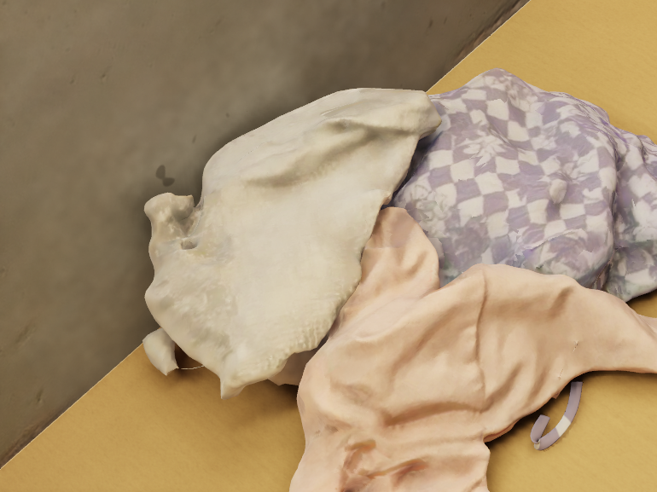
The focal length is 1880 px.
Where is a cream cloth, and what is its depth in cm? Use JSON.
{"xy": [266, 243], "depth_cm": 112.6}
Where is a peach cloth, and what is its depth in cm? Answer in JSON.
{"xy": [456, 383], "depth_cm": 107.5}
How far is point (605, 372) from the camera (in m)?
1.127
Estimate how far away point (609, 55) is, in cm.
129.6
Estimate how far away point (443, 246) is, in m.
1.132
